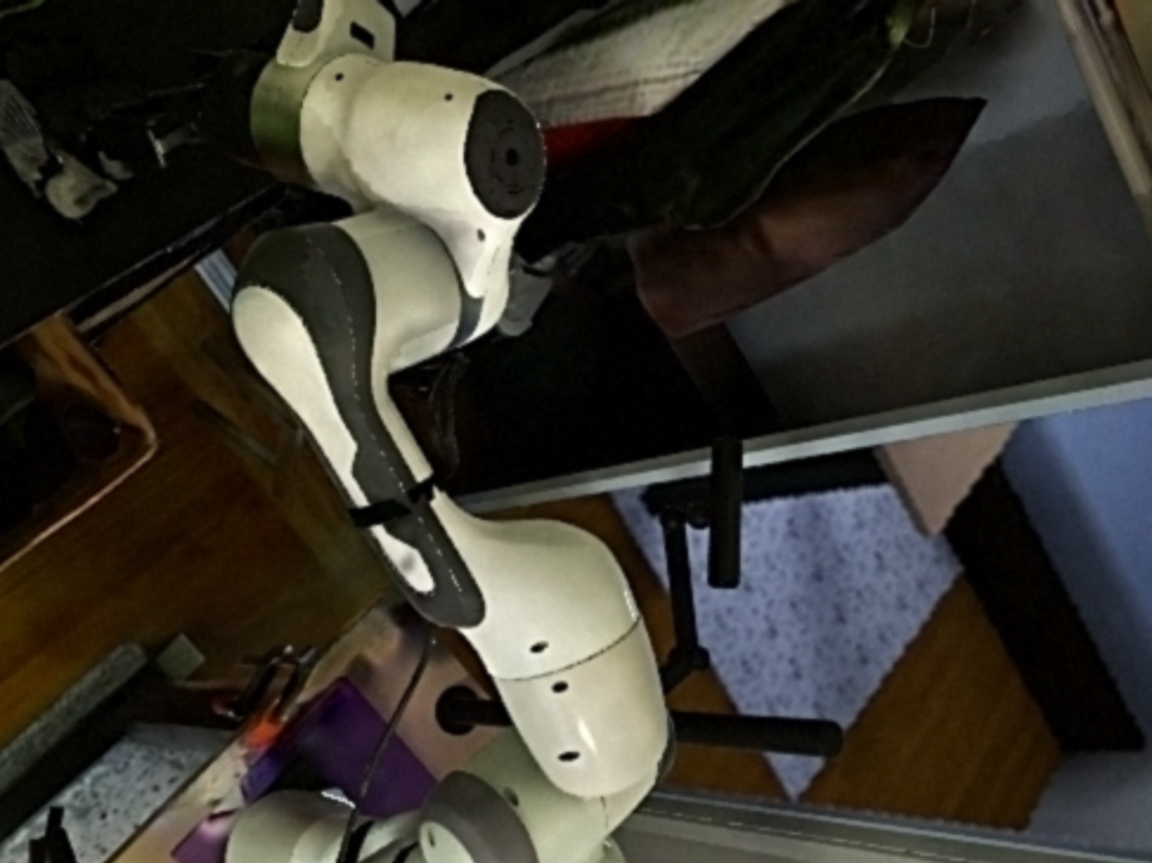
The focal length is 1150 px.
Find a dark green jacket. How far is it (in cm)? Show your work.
Position in the image: (824, 83)
Edge pixels: (771, 82), (820, 132)
Size in the image = sqrt((820 - 771)^2 + (132 - 82)^2) = 70 px
True size ≈ 9.3 cm
Depth = focal length * true size / size in the image = 1150 * 9.3 / 70 = 152.8 cm
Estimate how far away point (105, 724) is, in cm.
211.0
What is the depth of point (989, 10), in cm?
182.5
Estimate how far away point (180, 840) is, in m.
1.33
